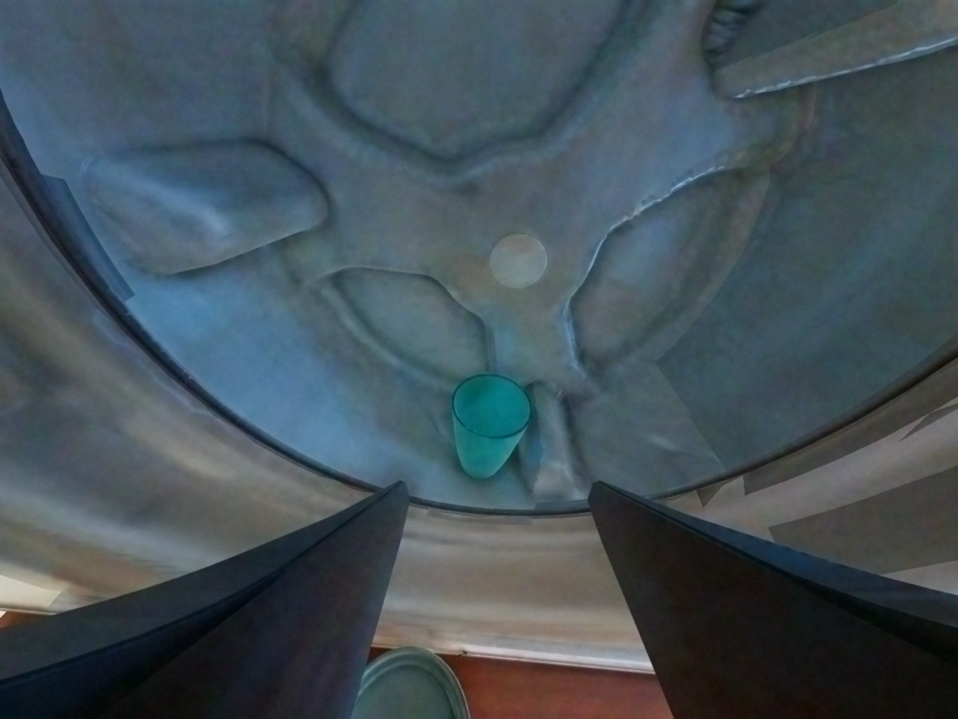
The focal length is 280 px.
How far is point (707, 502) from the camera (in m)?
0.12
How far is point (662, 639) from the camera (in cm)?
6.5
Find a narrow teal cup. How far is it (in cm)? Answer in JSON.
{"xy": [480, 420], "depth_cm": 17.1}
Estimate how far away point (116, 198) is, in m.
0.07
